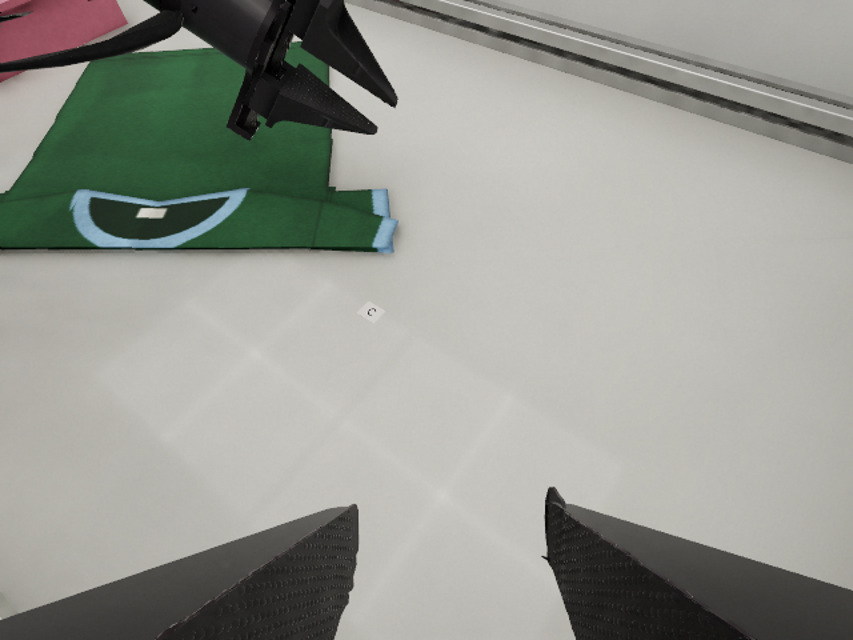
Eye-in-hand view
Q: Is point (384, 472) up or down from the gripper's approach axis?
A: down
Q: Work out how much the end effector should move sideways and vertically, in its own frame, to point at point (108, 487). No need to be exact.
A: 22cm left; 7cm down
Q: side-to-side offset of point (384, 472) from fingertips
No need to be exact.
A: 4cm left
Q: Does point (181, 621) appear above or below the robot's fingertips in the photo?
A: below
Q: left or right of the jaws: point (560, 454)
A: right
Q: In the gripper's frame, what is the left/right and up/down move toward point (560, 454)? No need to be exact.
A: 7cm right; 5cm down
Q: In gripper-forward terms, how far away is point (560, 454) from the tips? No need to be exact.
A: 20cm
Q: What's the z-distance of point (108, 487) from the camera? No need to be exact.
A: 31cm
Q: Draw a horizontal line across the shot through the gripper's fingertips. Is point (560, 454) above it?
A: yes
